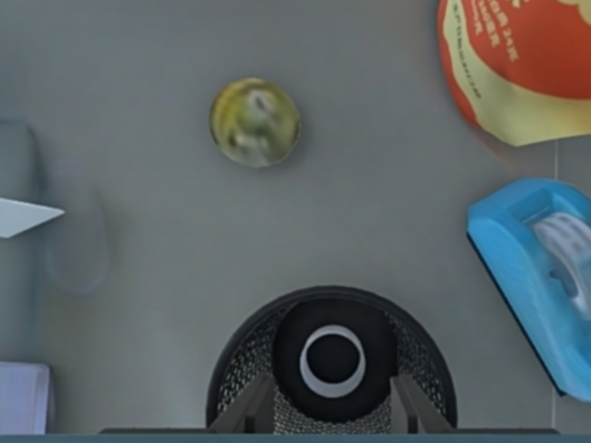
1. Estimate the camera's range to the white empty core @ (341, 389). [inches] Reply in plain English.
The white empty core @ (341, 389) has a depth from the camera of 9.4 inches.
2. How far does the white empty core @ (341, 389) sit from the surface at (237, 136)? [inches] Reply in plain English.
Between the surface at (237, 136) and the white empty core @ (341, 389), the distance is 5.9 inches.
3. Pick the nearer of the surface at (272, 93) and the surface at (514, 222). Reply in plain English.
Of the two, the surface at (272, 93) and the surface at (514, 222), the one nearest the camera is the surface at (514, 222).
